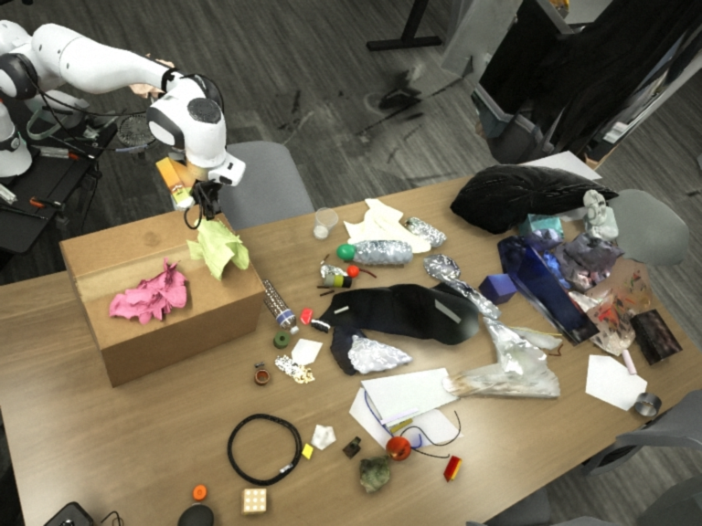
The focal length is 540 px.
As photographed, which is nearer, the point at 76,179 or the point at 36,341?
the point at 36,341

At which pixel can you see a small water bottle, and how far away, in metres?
(281, 308), 1.783 metres

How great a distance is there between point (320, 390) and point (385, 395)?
215mm

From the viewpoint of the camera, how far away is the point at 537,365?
195.4cm

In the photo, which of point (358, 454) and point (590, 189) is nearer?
point (358, 454)

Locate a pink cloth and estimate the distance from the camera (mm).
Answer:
(168, 286), 1438 mm

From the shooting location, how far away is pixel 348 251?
197.6 centimetres

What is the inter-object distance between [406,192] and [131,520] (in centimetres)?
156.0

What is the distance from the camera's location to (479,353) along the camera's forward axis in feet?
6.45

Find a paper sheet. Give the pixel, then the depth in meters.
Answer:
(428, 425), 1.761 meters

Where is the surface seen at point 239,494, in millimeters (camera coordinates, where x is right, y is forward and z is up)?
(-309, 1501, -645)

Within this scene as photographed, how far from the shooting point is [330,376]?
1762mm

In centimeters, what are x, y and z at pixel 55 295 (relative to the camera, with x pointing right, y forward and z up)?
(-91.1, 166.2, -10.0)

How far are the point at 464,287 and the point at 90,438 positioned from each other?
4.456 ft

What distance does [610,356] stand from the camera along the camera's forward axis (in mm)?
2124

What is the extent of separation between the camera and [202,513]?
1.36 meters

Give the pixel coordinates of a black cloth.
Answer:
(371, 306)

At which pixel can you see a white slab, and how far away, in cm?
(418, 391), 180.5 cm

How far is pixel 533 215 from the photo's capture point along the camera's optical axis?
2.32 m

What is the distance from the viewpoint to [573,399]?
1.97 m

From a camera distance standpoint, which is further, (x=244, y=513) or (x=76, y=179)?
(x=76, y=179)

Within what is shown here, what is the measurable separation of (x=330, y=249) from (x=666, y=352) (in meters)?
1.38
